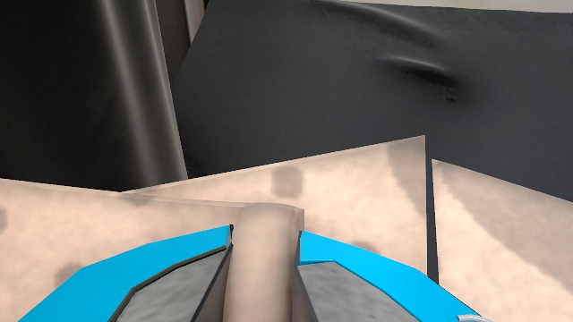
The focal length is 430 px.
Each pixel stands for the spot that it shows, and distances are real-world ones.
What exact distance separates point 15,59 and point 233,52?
70.2 cm

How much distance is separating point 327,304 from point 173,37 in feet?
3.844

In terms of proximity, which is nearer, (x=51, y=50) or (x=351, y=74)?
(x=51, y=50)

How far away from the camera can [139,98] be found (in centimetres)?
31.0

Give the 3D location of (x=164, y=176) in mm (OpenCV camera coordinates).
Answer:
(-108, 14, 375)

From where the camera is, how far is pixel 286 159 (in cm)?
63.6

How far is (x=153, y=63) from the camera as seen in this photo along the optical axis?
33.7 centimetres

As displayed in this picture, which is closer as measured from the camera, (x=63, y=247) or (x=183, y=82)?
(x=63, y=247)

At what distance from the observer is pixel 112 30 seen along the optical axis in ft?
0.804

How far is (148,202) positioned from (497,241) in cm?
8.6

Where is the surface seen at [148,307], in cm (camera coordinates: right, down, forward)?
(-2.0, 2.1, 6.2)

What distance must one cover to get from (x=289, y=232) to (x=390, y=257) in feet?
0.093

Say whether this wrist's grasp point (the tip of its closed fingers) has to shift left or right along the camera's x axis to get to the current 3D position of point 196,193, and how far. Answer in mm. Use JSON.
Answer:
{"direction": "left", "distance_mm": 18}

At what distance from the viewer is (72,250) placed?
0.099 meters

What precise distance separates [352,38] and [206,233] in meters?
0.887

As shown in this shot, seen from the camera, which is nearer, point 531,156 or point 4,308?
point 4,308

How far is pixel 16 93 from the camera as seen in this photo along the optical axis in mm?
185

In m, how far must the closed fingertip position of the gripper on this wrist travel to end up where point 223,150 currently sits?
0.560

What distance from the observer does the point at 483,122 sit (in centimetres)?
71.2

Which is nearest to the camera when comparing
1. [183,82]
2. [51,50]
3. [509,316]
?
[509,316]

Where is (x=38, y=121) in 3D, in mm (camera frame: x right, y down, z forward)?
(-117, -19, 201)

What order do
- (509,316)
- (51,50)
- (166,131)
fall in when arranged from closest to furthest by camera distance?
(509,316), (51,50), (166,131)

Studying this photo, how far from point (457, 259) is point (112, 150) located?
0.714 feet

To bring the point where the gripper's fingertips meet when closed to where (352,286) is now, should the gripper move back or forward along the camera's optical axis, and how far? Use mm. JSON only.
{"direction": "back", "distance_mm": 28}

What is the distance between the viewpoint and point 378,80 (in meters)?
0.796

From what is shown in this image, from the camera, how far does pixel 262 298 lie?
0.249 ft

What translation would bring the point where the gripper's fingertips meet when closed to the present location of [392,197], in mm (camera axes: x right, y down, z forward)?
(30, -13, 7)
